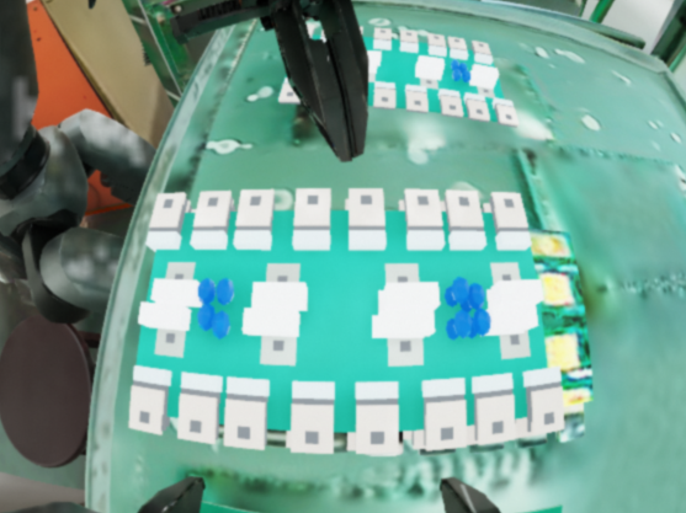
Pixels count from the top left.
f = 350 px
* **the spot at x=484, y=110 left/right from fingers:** Right: 10.7 centimeters.
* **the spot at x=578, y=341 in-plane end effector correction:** Right: 11.6 centimeters; up: 3.6 centimeters.
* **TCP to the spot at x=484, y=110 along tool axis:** 13.7 centimeters.
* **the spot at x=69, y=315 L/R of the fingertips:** Left.
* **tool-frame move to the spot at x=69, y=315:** Left: 30.0 centimeters; down: 2.4 centimeters; forward: 21.7 centimeters.
